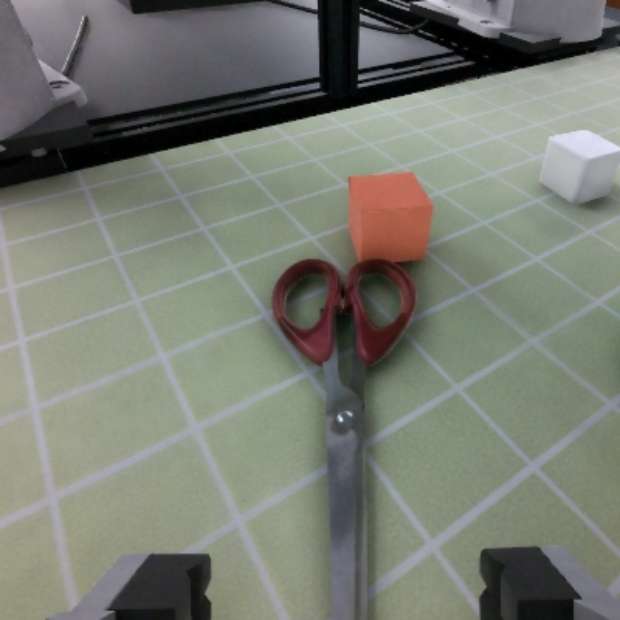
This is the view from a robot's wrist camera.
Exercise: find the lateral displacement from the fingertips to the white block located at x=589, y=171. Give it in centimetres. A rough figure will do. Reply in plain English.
The left/right gap between the gripper fingers and the white block located at x=589, y=171 measures 15 centimetres to the right.

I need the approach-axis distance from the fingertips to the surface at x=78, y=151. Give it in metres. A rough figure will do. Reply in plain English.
In the pointing direction, the distance still to close between the jaws and the surface at x=78, y=151 is 0.31 metres.

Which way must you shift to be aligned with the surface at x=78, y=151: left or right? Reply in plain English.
From the hand's current position, the surface at x=78, y=151 is to the left.

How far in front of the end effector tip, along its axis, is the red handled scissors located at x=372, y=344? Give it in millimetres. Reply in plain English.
To be level with the red handled scissors located at x=372, y=344, the gripper must still advance 100 millimetres.

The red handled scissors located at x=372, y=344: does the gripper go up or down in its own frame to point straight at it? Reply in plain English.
To aim directly at the red handled scissors located at x=372, y=344, the end effector must shift, in its own frame, up.

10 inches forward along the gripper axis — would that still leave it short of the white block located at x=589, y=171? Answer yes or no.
no

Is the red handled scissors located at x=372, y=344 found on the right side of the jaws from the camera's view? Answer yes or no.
yes

